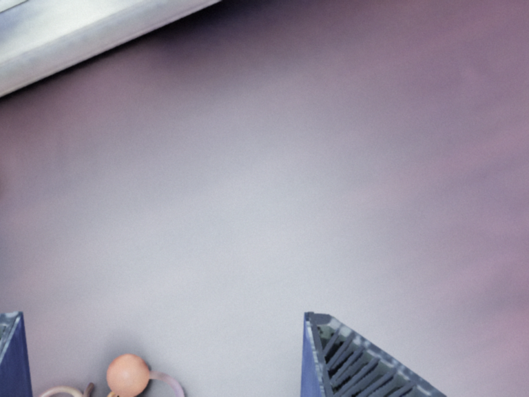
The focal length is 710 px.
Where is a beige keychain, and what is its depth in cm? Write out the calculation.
Pixel: (131, 382)
Edges: (106, 375), (169, 375)
Size in pixels = 169 - 106 = 63 px
Actual size ~ 2.3 cm
Distance from the camera = focal length * actual size / size in pixels = 710 * 2.3 / 63 = 25.9 cm
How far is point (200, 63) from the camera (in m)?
0.297
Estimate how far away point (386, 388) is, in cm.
11.5
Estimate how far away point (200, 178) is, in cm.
28.5
